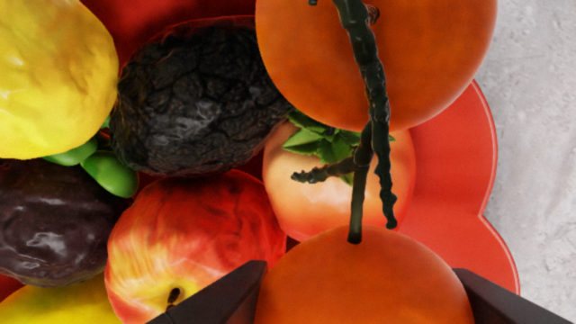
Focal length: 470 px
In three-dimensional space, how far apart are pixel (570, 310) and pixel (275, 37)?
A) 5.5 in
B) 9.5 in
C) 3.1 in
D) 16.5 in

B)

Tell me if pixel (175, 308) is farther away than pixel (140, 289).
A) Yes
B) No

B)

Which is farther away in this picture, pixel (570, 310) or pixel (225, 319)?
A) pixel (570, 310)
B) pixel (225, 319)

A)

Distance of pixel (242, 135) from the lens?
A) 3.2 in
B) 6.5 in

B)

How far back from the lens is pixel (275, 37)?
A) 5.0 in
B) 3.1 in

B)

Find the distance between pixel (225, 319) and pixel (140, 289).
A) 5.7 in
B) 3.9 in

B)

